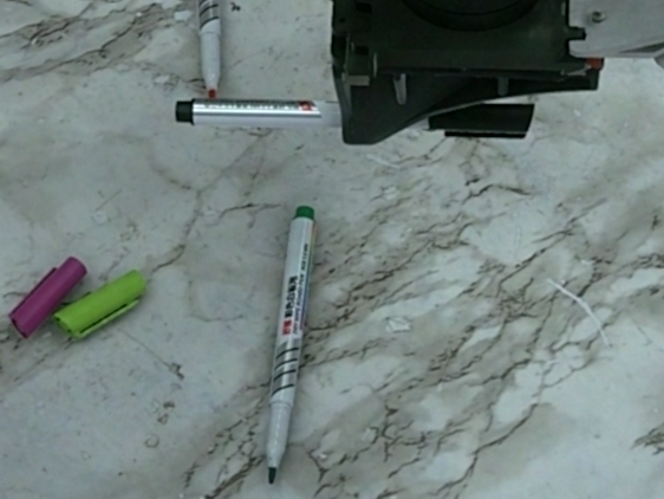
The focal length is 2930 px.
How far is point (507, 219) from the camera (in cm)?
133.0
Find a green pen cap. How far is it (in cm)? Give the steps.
Position in the image: (118, 296)
Edge pixels: (61, 329), (144, 281)
Apparent span = √((144 − 61)² + (329 − 281)²) = 96 px
Actual span ≈ 4.1 cm
Depth = focal length × actual span / apparent span = 2930 × 4.1 / 96 = 125.1 cm
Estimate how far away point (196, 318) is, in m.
1.285
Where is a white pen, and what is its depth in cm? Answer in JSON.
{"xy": [221, 112], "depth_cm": 115.8}
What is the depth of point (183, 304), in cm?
128.9
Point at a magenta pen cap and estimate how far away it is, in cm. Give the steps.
Position in the image: (32, 311)
Edge pixels: (16, 328), (79, 260)
Apparent span = √((79 − 16)² + (328 − 260)²) = 93 px
Actual span ≈ 4.1 cm
Depth = focal length × actual span / apparent span = 2930 × 4.1 / 93 = 129.2 cm
